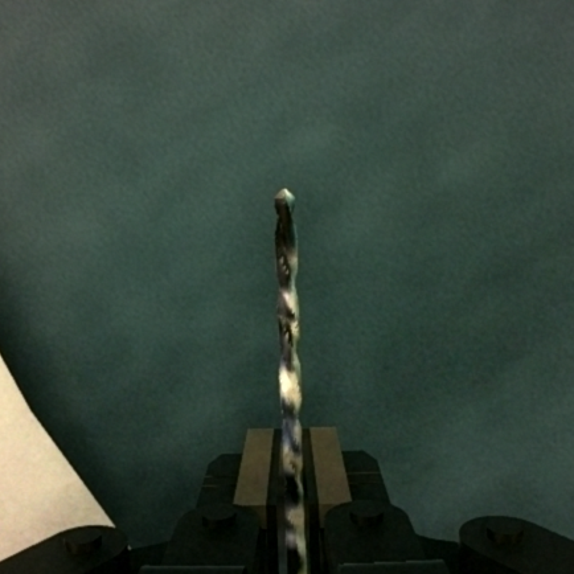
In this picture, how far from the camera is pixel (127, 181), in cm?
18 centimetres
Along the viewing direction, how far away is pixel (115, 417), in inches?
7 inches
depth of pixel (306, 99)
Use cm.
18 centimetres
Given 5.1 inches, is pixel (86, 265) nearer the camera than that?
no
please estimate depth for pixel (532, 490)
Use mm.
190 millimetres
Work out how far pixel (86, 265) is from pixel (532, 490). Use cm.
12 centimetres
